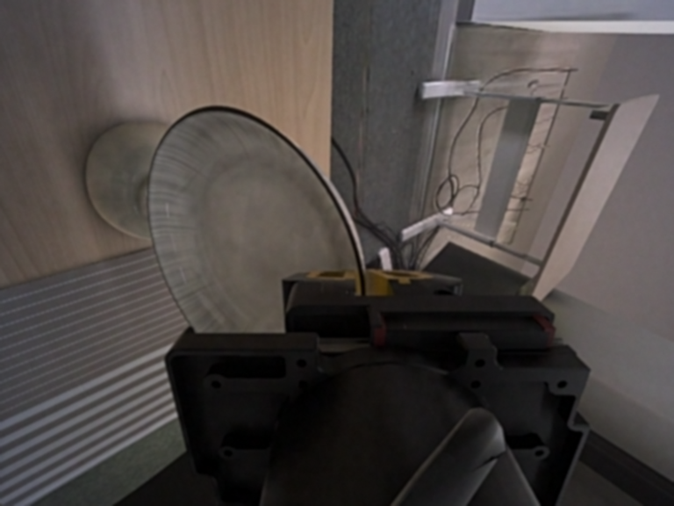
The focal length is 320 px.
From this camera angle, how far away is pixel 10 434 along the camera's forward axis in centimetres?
35.5

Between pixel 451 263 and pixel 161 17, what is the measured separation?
1.886 metres

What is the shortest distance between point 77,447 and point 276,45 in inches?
22.11

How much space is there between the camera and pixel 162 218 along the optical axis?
0.240 m

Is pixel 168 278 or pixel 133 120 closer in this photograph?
pixel 168 278

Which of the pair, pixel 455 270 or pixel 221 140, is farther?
pixel 455 270

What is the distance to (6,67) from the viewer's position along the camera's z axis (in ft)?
0.803

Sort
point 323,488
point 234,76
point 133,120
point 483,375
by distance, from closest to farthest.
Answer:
point 323,488 < point 483,375 < point 133,120 < point 234,76

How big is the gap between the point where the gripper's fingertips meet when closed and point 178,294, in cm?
16.1

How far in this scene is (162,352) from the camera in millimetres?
438

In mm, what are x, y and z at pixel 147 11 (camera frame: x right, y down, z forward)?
(-168, -214, 284)

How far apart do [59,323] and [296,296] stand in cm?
38.4

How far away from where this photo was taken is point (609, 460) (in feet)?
3.292

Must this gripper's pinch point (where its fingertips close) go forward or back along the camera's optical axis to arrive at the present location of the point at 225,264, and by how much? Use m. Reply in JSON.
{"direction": "forward", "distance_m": 0.069}

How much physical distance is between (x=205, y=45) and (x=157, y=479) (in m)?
1.488

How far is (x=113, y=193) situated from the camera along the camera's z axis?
11.18 inches

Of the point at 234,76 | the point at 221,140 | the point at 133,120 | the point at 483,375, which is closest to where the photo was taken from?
the point at 483,375

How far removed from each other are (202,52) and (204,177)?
186 mm

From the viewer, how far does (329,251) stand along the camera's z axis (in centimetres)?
18.8

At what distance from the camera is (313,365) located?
72 mm

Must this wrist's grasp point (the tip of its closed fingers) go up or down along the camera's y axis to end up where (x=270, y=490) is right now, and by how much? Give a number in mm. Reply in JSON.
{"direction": "down", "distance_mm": 30}

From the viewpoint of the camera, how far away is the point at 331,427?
60 millimetres

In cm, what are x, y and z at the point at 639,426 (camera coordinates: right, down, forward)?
(110.3, 63.3, 116.8)

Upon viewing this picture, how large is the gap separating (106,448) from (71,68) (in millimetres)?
472

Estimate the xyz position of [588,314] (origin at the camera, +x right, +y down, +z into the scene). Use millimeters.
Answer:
(1209, 293, 1538)

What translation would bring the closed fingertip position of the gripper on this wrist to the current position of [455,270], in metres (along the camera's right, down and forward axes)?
(0.698, 0.087, 1.736)

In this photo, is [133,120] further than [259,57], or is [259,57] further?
[259,57]
